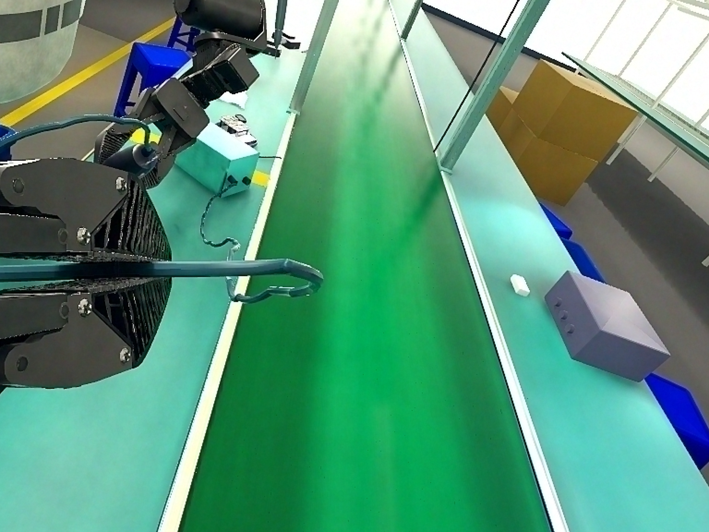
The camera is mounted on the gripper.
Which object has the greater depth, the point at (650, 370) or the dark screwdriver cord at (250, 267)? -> point at (650, 370)
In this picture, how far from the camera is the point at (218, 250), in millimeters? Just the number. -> 889
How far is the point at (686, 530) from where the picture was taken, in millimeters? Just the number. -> 826
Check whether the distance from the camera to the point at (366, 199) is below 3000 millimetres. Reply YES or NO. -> YES.
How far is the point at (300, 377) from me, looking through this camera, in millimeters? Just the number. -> 748
